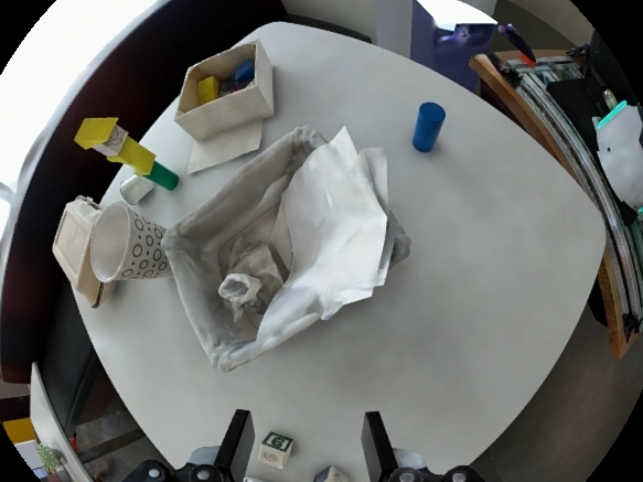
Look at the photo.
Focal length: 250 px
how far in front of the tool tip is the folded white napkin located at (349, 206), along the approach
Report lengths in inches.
3.2

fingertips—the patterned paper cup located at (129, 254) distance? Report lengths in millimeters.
211

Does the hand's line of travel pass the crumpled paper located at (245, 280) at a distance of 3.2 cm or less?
no

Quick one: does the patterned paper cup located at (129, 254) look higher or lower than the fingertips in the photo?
higher

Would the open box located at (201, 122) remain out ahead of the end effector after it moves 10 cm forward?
yes

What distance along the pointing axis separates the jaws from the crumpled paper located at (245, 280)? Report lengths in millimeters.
104

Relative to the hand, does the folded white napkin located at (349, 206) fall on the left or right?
right

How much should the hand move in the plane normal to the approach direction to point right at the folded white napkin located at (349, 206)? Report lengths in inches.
1.1 to the right and 4.4 up

